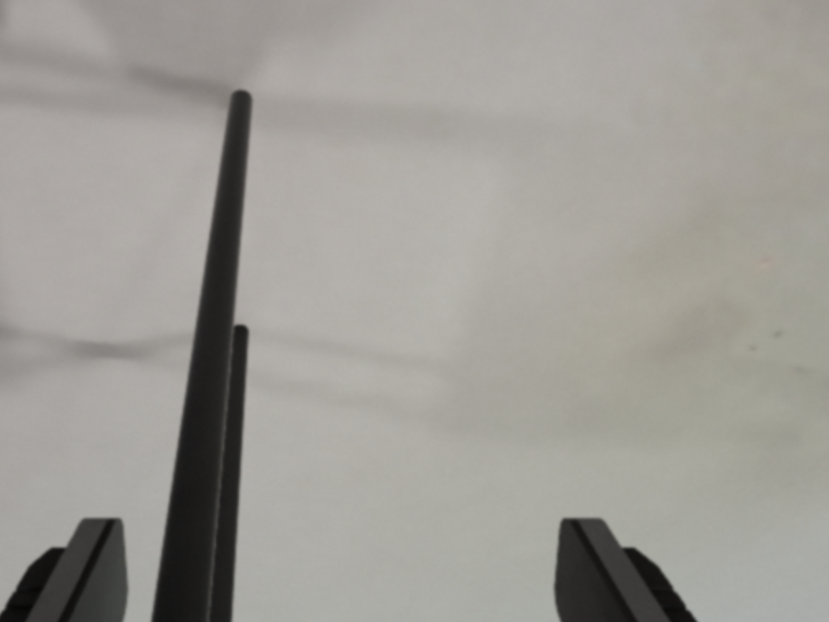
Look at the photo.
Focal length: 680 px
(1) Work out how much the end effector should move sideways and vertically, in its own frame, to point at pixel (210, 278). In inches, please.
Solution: Left 3in, down 1in
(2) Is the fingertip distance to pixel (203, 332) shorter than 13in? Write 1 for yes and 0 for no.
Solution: 1
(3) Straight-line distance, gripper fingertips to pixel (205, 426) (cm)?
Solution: About 19cm
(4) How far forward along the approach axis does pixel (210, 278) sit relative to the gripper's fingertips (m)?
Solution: About 0.27m
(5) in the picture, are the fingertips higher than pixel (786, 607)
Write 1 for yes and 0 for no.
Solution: 1
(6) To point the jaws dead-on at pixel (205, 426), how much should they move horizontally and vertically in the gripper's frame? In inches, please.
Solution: Left 2in, down 3in
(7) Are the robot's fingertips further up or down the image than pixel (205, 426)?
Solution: Down
